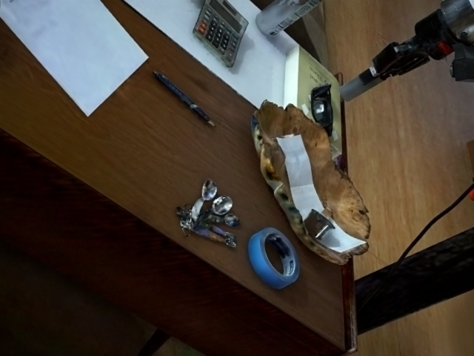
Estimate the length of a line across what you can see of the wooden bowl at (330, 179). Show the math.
True span ≈ 31.0 cm
Edges: (266, 99), (349, 258)
Span in the image = sqrt((349 - 266)^2 + (258 - 99)^2) = 179 px
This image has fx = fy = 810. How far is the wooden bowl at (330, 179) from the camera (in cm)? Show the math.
Depth = focal length * true span / span in the image = 810 * 31.0 / 179 = 140.3 cm
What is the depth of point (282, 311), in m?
1.259
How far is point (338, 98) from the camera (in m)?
1.675
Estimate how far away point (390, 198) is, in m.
2.690
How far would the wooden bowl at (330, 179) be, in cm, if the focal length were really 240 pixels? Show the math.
Depth = focal length * true span / span in the image = 240 * 31.0 / 179 = 41.6 cm
